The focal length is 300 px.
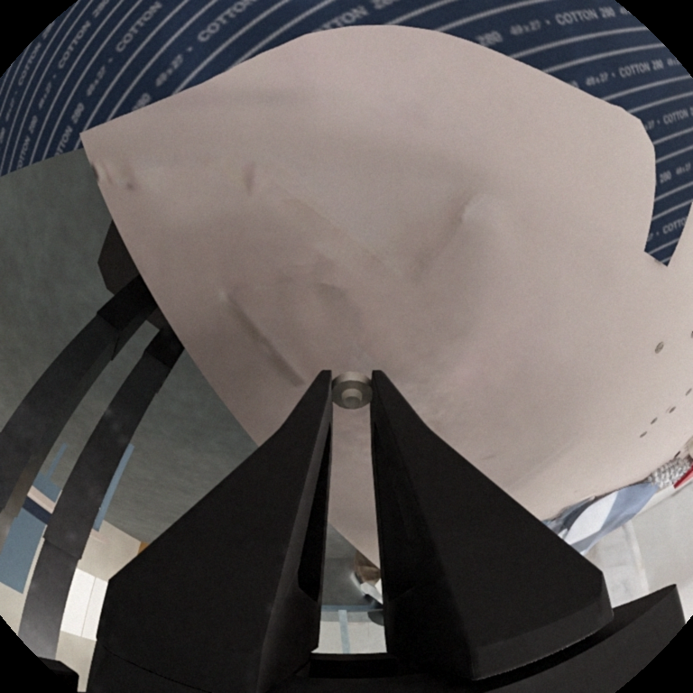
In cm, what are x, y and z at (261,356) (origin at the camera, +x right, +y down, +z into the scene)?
(-5.0, 0.6, 17.2)

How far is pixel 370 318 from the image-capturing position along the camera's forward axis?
15.5cm

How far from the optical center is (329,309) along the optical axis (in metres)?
0.151

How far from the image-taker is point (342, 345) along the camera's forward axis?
165 millimetres

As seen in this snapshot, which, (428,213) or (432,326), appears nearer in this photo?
(428,213)

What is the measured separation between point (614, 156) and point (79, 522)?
0.496 metres

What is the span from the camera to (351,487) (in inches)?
10.75

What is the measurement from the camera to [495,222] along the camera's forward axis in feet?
0.392

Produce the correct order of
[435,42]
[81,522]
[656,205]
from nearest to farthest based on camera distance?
[435,42] → [656,205] → [81,522]

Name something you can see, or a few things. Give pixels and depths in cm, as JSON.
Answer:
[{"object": "grey ring", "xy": [358, 387], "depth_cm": 8.3}]

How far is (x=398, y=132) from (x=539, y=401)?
20.3 cm

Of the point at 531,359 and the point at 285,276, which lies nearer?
the point at 285,276

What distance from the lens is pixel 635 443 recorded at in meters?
0.258

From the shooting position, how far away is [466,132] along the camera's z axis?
0.096 meters

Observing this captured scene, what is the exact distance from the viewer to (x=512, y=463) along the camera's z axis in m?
0.252

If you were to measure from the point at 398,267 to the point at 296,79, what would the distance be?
96 millimetres

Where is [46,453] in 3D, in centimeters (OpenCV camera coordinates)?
(-36.8, 13.1, 22.2)

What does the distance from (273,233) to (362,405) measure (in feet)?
0.286
